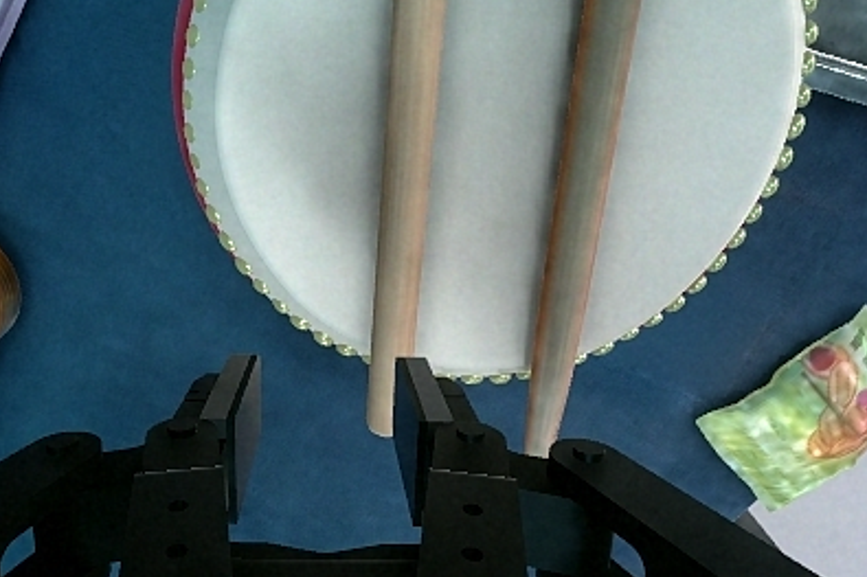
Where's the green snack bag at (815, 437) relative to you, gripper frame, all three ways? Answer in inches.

Right: 10.7 inches, then down: 4.4 inches, then forward: 7.6 inches.

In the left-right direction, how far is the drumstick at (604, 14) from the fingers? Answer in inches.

Right: 3.1 inches.

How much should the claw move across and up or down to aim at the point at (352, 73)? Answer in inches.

Right: 0.3 inches, then up: 3.1 inches.

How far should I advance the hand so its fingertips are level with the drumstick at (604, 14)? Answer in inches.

2.4 inches.

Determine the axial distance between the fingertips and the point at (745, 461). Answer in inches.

8.3 inches.

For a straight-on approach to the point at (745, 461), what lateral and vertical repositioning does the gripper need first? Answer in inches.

Right: 9.8 inches, then down: 5.4 inches.

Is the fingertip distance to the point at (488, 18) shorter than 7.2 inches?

Yep.

